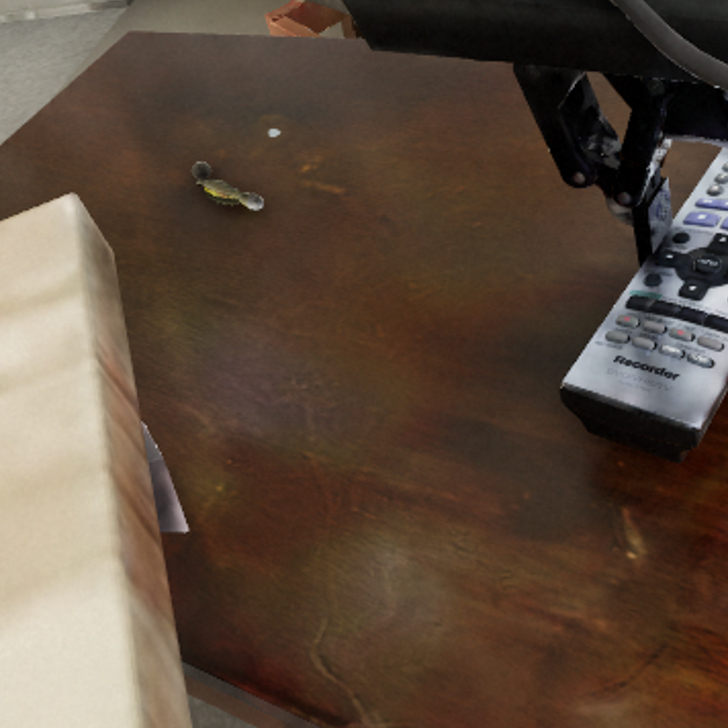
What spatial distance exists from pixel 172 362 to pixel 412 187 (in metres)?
0.152

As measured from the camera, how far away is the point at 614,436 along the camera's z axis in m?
0.335

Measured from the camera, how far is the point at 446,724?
1.012 ft

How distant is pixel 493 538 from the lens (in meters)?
0.345

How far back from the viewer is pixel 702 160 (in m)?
0.441

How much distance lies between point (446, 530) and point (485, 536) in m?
0.015

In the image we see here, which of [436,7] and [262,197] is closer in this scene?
[436,7]

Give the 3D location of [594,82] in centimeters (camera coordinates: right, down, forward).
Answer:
(12.8, -15.6, 50.6)

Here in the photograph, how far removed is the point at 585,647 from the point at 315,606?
9.5 cm

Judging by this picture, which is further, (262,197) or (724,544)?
(262,197)

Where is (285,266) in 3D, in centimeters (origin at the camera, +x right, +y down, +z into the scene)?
(-4.0, -4.9, 47.6)

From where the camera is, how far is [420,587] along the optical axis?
13.43 inches

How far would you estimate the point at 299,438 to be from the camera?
401 mm

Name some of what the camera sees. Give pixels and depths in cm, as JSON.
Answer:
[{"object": "silver remote", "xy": [661, 379], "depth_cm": 32.1}]

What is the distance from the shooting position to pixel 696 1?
18.4 centimetres

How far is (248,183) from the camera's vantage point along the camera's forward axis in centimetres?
53.5

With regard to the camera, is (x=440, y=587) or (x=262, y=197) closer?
(x=440, y=587)

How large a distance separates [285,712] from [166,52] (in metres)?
0.500
